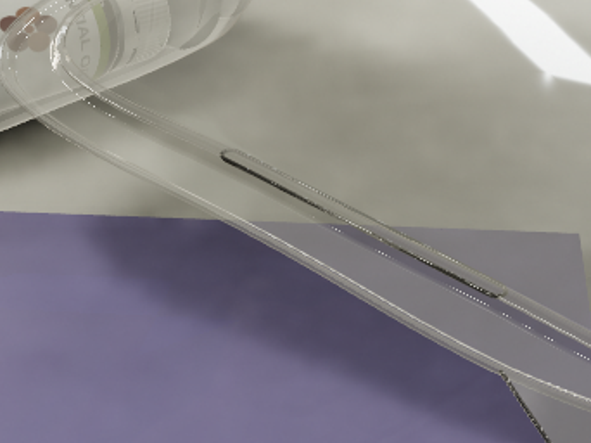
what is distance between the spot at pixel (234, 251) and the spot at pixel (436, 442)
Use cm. 6.3
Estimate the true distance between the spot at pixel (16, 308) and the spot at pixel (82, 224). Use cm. 3.2
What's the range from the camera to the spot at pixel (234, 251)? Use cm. 22.8
